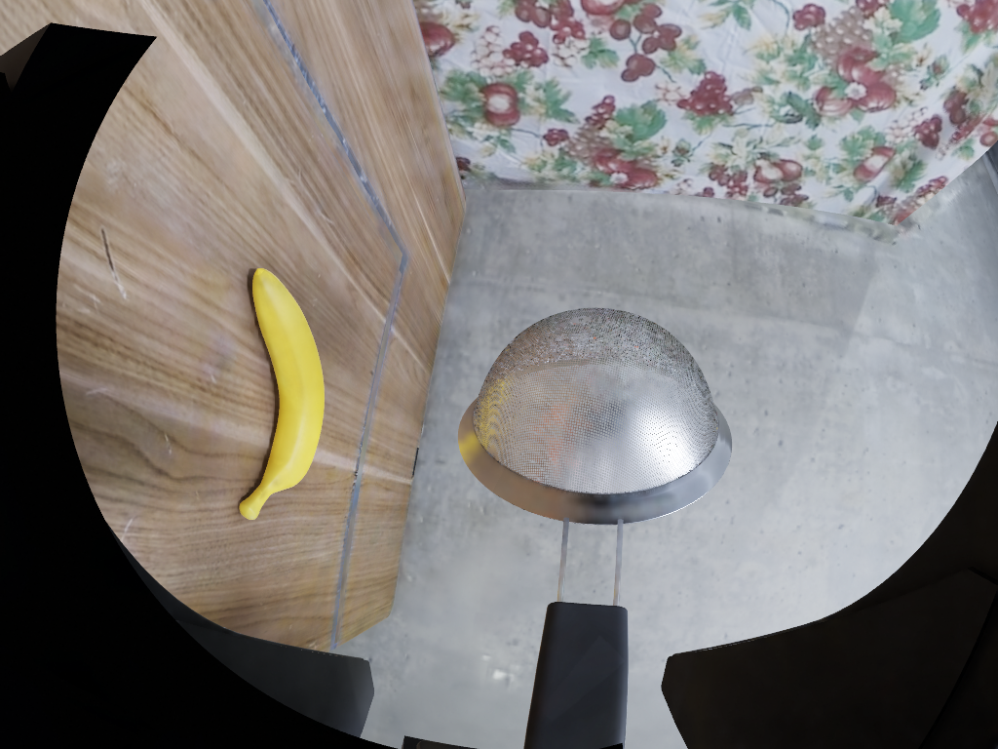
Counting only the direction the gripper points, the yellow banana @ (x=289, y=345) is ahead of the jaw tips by 8.5 in.
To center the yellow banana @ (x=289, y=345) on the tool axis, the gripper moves 5.8 in to the left and 2.7 in up.
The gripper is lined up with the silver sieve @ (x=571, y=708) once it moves 0.7 in to the right and 1.5 in down.
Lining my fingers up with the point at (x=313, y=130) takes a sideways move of 6.0 in to the left.
